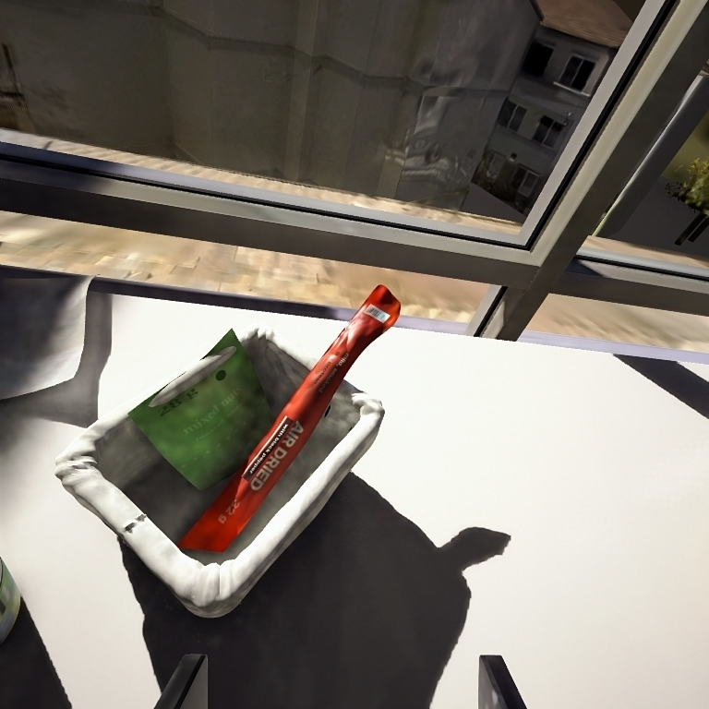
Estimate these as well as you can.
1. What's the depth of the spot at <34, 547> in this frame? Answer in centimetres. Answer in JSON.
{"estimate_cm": 28.0}
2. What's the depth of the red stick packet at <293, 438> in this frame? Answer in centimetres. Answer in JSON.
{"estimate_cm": 31.2}
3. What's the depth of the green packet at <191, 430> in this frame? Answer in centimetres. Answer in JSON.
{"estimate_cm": 30.1}
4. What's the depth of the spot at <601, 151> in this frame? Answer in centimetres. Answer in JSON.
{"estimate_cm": 53.7}
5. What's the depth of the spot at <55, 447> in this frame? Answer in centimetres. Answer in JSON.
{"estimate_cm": 33.2}
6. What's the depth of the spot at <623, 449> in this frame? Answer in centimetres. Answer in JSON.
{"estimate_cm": 47.3}
